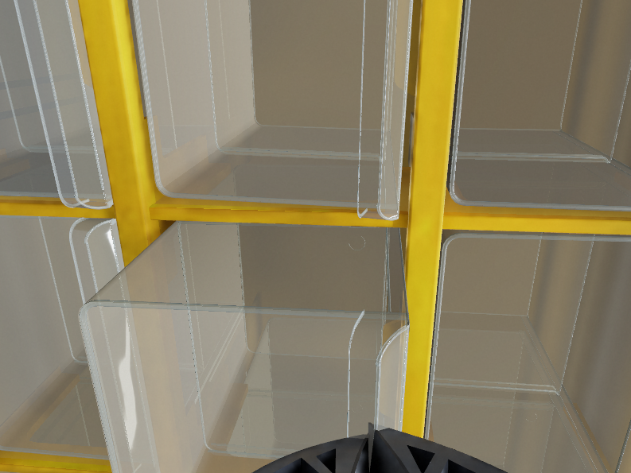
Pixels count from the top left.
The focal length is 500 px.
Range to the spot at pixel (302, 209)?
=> 0.163 meters.
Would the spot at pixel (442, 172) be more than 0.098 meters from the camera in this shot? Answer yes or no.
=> Yes.
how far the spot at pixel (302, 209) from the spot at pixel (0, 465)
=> 0.182 meters.
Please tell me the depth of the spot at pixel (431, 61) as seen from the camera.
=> 0.137 meters.
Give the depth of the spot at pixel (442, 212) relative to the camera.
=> 0.152 meters.
